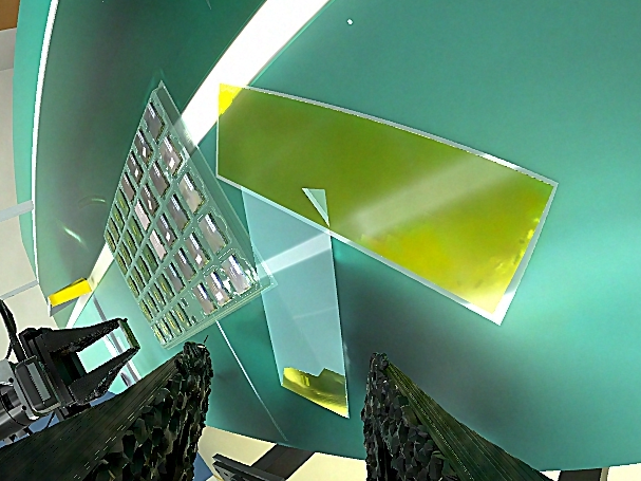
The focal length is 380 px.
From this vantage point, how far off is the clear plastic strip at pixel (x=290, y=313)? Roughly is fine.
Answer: Around 29 cm
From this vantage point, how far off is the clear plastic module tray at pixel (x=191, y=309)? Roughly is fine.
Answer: Around 40 cm
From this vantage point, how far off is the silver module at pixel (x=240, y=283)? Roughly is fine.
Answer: Around 30 cm
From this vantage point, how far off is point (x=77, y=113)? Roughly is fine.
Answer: Around 48 cm
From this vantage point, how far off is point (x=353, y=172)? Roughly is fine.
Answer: Around 21 cm
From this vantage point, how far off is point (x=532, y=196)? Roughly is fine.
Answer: Around 15 cm
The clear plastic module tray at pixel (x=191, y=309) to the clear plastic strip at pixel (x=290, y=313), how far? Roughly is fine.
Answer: Around 16 cm
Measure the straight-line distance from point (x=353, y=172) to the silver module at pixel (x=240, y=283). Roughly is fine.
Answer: Around 15 cm
